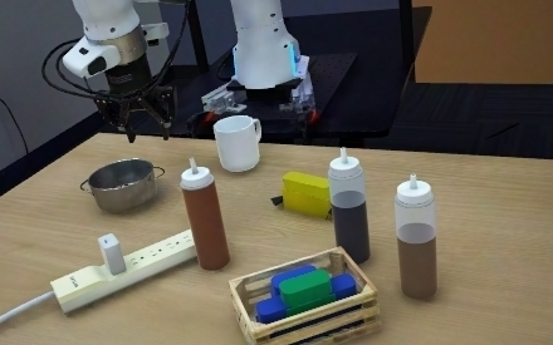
Estimate how far from the lens the white mug near 245,153 is. Round it. Say it as you would aloud. One hundred twenty centimetres
How far apart are the white mug near 245,153 and the white power strip near 82,280 in real space, point to point? Round it. Say it as you would aloud. Forty-one centimetres
Which has more distance from the camera: the light brown wooden crate near 259,331 or the white power strip near 82,280? The white power strip
